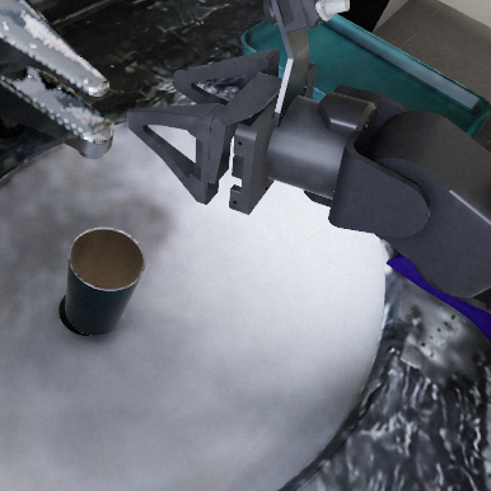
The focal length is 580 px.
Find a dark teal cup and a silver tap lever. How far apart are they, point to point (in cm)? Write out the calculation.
Dark teal cup: at (102, 299), depth ≈ 55.3 cm
Silver tap lever: at (6, 9), depth ≈ 44.4 cm
Gap in the image plane ≈ 24.5 cm
Depth gap = 55.3 - 44.4 = 10.9 cm
Distance = √(gap in the image plane² + depth gap²) = √(24.5² + 10.9²) = 26.8 cm
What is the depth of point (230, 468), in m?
0.49
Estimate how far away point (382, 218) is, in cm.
33.6
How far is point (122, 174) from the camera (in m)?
0.65
